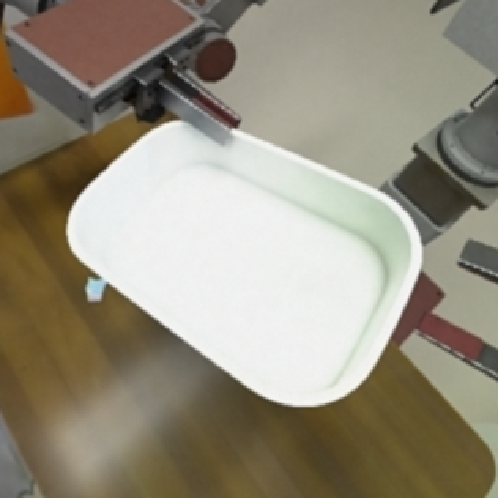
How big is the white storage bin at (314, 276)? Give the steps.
Physical span ~ 25.3 cm
Edge pixels: (94, 180), (393, 330)
Span in the image = sqrt((393 - 94)**2 + (330 - 180)**2) = 335 px
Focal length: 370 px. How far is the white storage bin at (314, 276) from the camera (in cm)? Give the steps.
Depth = focal length * physical span / span in the image = 370 * 25.3 / 335 = 27.9 cm
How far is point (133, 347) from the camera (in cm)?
64.4
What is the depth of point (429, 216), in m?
0.688
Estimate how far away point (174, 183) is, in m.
0.377
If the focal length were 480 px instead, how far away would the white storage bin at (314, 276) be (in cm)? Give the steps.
Depth = focal length * physical span / span in the image = 480 * 25.3 / 335 = 36.3 cm
